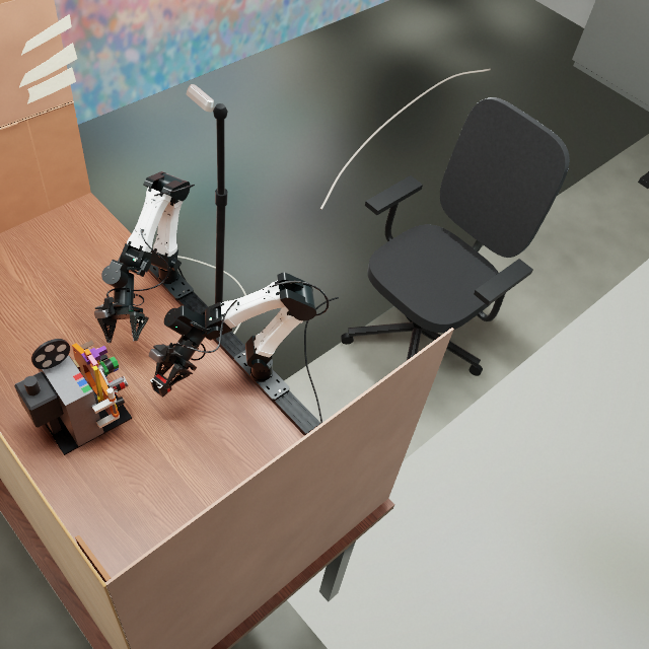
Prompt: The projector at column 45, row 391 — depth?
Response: About 2.00 m

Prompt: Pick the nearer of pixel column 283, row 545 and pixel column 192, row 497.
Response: Pixel column 283, row 545

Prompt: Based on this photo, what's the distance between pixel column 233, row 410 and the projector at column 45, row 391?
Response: About 0.55 m

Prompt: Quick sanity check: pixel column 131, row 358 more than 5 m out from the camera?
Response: No

